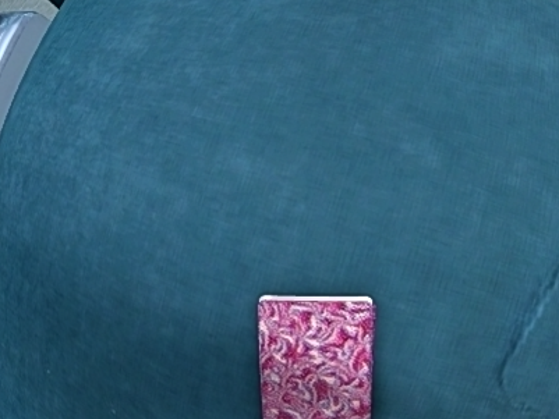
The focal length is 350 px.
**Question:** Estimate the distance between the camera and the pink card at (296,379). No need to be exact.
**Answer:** I'd estimate 16cm.

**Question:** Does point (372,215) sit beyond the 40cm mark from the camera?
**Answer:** no

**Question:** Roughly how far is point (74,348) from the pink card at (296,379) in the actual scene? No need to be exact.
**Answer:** My estimate is 15cm.

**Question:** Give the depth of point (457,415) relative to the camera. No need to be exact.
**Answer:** Looks like 15cm.

